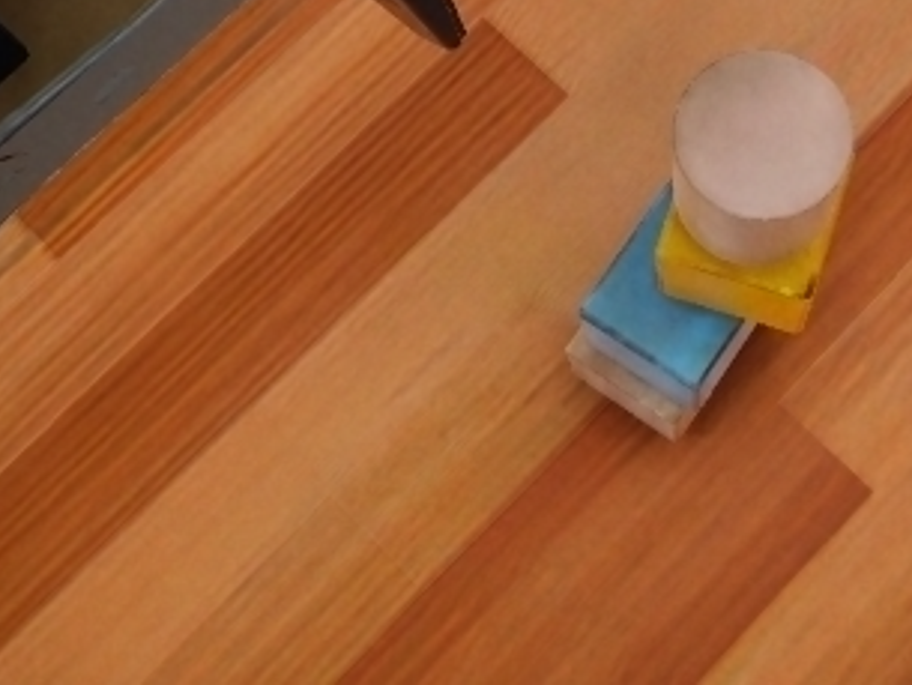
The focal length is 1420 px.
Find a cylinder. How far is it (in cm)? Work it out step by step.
Position in the image: (766, 109)
Opposite edges: (673, 157), (852, 157)
Size in pixels = 852 - 673 = 179 px
Actual size ≈ 2.8 cm
Depth = focal length * actual size / size in pixels = 1420 * 2.8 / 179 = 22.2 cm
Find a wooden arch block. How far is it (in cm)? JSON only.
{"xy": [617, 378], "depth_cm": 30.7}
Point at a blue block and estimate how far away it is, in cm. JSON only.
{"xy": [668, 351], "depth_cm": 27.9}
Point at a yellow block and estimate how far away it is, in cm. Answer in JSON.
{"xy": [755, 300], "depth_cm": 26.2}
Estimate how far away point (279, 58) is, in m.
0.361
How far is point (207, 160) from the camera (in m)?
0.354
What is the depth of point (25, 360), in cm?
34.2
